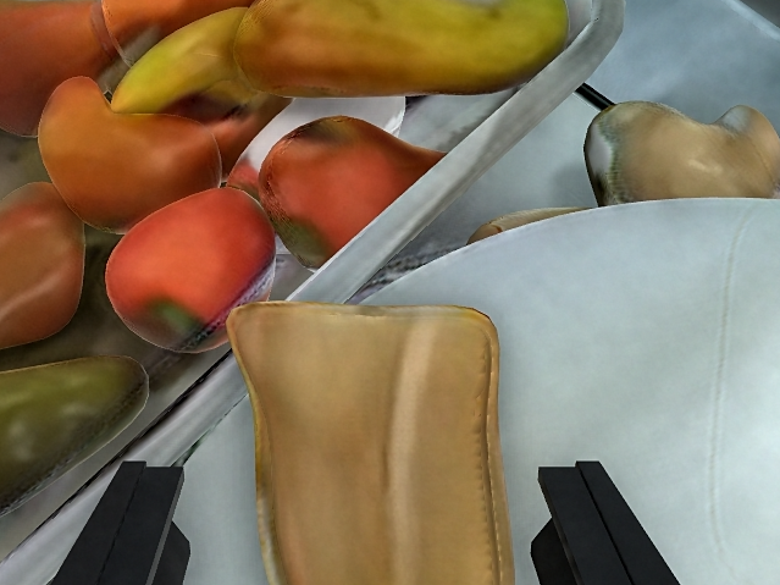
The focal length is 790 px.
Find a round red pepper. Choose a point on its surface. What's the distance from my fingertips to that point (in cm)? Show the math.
Where the fingertips would meet: pixel (359, 482), depth ≈ 16.7 cm
Round red pepper: pixel (200, 282), depth ≈ 27.9 cm
Ahead = object depth - fingertip depth = 27.9 - 16.7 = 11.2 cm
Right of the fingertips ≈ -5.4 cm
Down from the fingertips ≈ -3.8 cm
Total distance = √(ahead² + right² + down²) = √(11.2² + (-5.4)² + (-3.8)²) = 13.0 cm
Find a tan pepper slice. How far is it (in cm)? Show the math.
Pixel: (372, 457)
Opposite edges: (255, 478), (502, 462)
Span in the image = √((502 - 255)² + (478 - 462)²) = 248 px
Physical span ≈ 5.4 cm
Distance = focal length · physical span / span in the image = 790 · 5.4 / 248 = 17.2 cm
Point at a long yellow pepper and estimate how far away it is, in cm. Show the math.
Pixel: (299, 33)
Opposite edges: (238, 29), (570, 29)
Span in the image = 570 - 238 = 332 px
Physical span ≈ 12.8 cm
Distance = focal length · physical span / span in the image = 790 · 12.8 / 332 = 30.5 cm
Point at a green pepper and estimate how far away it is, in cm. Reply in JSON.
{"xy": [72, 413], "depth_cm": 26.8}
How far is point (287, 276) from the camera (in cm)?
33.7
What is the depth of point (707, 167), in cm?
30.8
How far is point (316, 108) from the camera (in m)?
0.323
